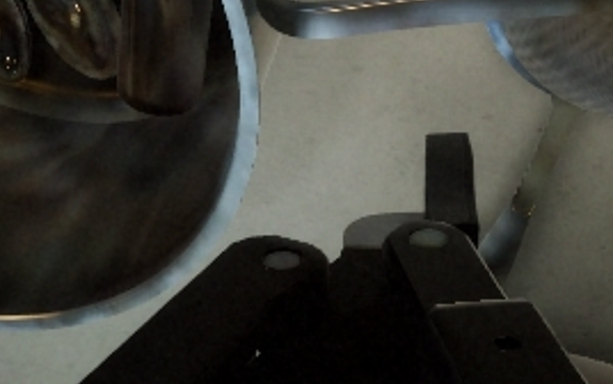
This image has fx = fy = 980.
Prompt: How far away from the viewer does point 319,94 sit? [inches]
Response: 13.0

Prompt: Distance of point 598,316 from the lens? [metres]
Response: 0.371

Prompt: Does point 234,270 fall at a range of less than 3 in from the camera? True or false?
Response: False

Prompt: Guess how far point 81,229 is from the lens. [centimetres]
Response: 28.6

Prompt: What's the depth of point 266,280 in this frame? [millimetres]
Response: 116

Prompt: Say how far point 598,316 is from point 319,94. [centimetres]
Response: 14.1

